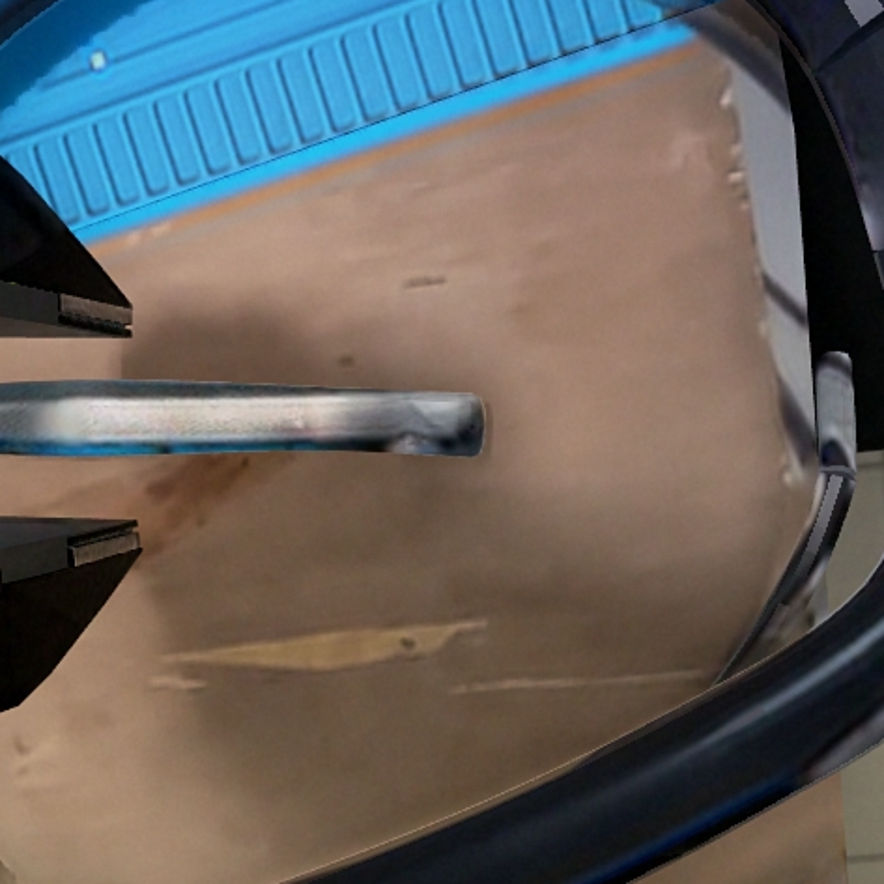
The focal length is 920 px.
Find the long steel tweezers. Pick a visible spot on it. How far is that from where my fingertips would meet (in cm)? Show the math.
Where the fingertips would meet: at (53, 429), depth ~ 15.8 cm
Long steel tweezers: at (227, 425), depth ~ 18.2 cm
Ahead = object depth - fingertip depth = 18.2 - 15.8 = 2.4 cm
Right of the fingertips ~ 2.2 cm
Down from the fingertips ~ -0.3 cm
Distance = sqrt(ahead**2 + right**2 + down**2) = sqrt(2.4**2 + 2.2**2 + (-0.3)**2) = 3.3 cm
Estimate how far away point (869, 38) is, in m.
0.148
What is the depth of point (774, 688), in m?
0.160
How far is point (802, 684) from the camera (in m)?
0.159
